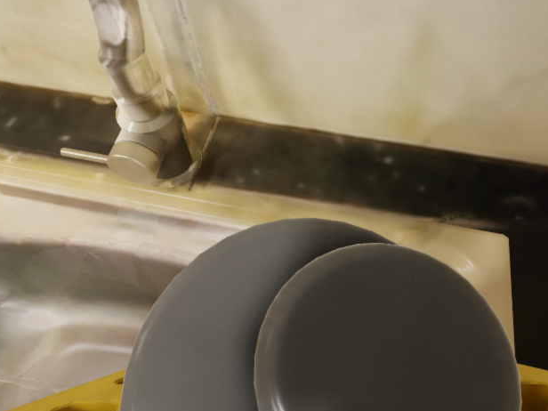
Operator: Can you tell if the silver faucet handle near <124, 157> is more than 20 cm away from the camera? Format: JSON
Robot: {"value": true}
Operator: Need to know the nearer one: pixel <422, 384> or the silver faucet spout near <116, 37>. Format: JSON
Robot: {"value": "pixel <422, 384>"}
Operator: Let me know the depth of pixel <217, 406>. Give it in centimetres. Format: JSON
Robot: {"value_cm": 3.3}
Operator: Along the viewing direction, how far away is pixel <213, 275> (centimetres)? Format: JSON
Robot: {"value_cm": 3.8}
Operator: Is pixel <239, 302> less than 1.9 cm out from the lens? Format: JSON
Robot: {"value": false}
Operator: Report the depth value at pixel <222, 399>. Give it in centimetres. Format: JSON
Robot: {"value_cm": 3.3}
